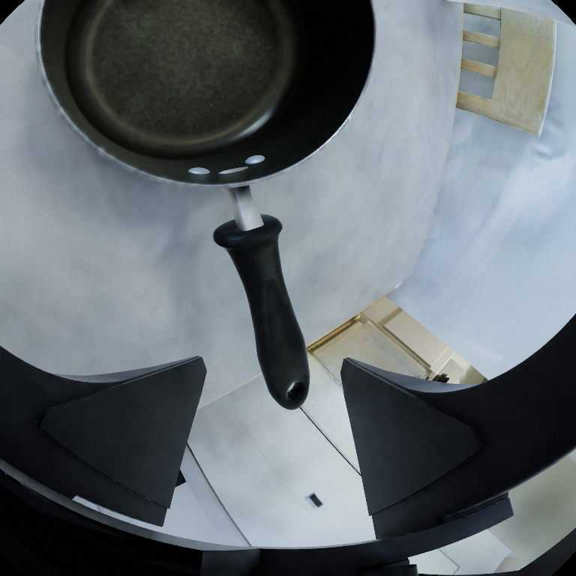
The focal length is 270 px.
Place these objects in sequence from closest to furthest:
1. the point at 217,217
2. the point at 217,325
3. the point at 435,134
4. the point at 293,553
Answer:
1. the point at 293,553
2. the point at 217,217
3. the point at 217,325
4. the point at 435,134

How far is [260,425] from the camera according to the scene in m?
1.608

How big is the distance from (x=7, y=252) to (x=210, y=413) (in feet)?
5.976

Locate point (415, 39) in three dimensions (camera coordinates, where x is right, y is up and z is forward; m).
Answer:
(0.149, 0.291, 0.192)

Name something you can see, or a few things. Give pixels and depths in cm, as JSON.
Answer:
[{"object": "wooden chair", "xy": [517, 90], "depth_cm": 23.5}, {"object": "black pot", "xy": [211, 127], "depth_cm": 15.6}]

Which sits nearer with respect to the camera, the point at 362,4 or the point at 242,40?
the point at 362,4

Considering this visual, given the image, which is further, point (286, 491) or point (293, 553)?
point (286, 491)

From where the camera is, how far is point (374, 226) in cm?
35.1

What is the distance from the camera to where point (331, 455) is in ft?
4.740

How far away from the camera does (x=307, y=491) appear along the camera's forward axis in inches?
50.23

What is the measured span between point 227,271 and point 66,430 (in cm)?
21.5

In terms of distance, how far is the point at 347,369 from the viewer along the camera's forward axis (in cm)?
11.0

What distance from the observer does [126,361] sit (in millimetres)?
225

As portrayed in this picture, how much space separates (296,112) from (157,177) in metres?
0.113

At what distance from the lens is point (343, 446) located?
1.485 m

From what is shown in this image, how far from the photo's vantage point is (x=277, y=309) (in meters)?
0.150

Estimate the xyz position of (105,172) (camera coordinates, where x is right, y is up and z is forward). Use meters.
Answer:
(-0.117, 0.074, 0.133)

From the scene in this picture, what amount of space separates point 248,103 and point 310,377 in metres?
1.898
